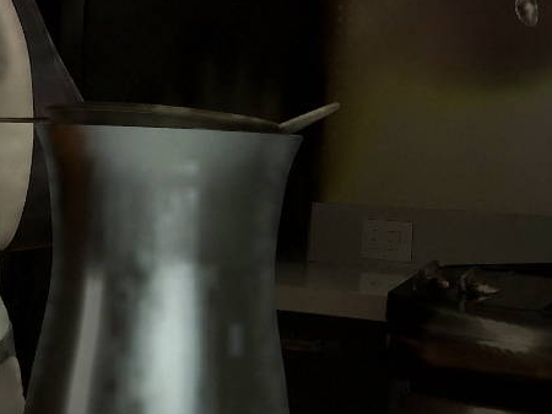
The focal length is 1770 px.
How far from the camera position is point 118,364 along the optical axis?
0.497 metres

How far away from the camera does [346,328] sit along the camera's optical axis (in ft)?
8.119

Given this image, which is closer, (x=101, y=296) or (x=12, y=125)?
(x=101, y=296)

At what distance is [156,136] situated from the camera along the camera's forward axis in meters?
0.493

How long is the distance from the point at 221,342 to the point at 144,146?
60 millimetres

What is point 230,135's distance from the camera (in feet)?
1.631

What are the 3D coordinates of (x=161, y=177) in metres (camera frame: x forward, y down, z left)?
(0.496, -0.008, 0.032)

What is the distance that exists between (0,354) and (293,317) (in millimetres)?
1680

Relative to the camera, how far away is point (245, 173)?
50.5 cm

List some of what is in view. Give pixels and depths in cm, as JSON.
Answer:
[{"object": "silver cylinder", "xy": [180, 275], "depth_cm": 50.0}]

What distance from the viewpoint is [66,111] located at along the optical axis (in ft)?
1.659

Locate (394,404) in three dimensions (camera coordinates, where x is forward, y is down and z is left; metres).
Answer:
(2.287, 0.255, -0.153)

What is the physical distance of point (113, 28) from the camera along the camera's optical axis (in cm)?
286.8

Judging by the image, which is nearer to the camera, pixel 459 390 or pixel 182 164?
pixel 182 164

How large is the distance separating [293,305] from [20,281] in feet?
1.732

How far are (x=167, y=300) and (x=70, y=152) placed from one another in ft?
0.166

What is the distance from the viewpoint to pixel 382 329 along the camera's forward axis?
243.6 cm

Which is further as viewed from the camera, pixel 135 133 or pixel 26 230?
pixel 26 230
